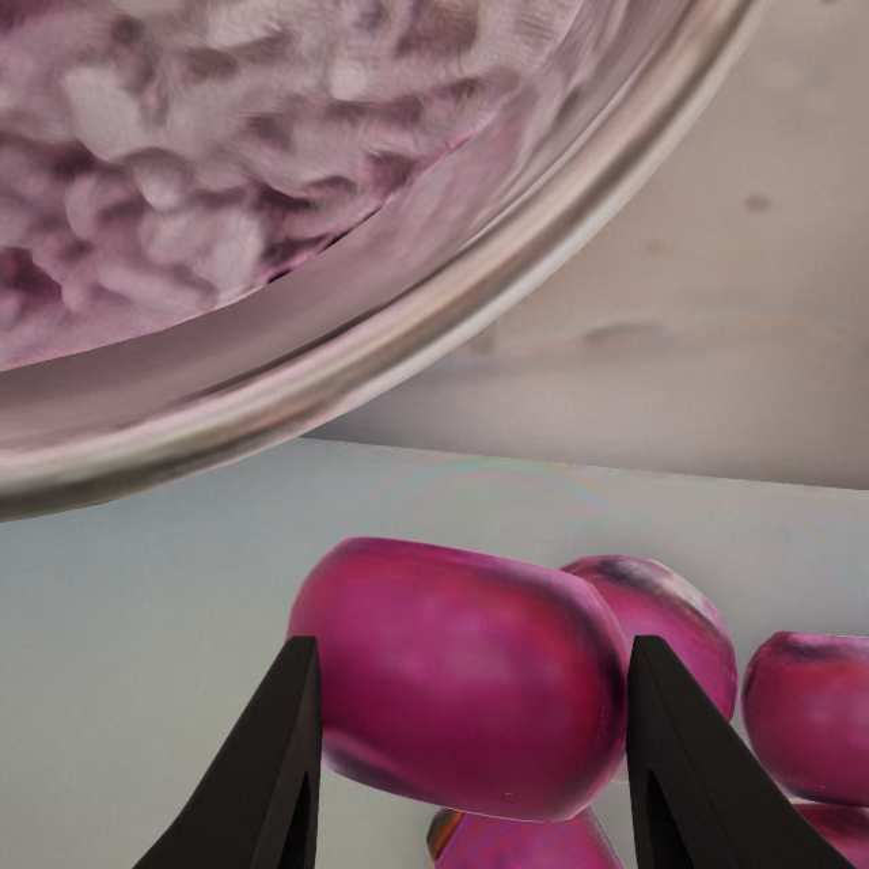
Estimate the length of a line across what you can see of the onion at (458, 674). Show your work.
True span: about 3.0 cm
Opposite edges: (434, 804), (481, 552)
Apparent span = sqrt((481 - 434)^2 + (804 - 552)^2) = 256 px
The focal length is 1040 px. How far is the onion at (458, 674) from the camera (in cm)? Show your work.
Distance = focal length * true span / apparent span = 1040 * 3.0 / 256 = 12.2 cm
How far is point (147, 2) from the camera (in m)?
0.164
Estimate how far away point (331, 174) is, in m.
0.185
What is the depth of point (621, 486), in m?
0.234
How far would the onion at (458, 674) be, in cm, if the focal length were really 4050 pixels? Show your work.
Distance = focal length * true span / apparent span = 4050 * 3.0 / 256 = 47.5 cm
